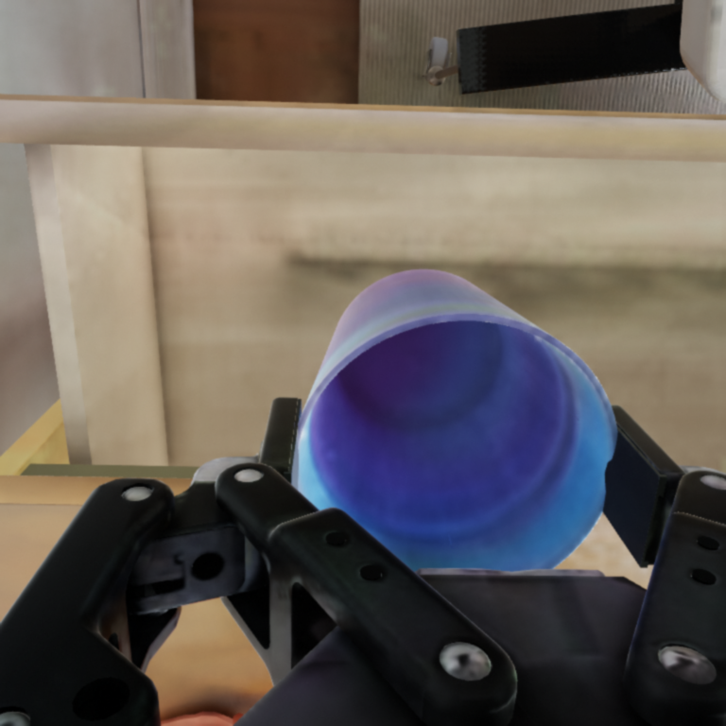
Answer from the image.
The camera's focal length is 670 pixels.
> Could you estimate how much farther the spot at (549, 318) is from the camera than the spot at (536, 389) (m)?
0.278 metres.
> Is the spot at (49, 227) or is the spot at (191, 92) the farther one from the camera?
The spot at (191, 92).
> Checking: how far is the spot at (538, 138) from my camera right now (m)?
0.271 metres.
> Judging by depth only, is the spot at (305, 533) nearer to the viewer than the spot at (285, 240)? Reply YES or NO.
YES.
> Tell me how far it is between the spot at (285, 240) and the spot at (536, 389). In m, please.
0.290 metres.
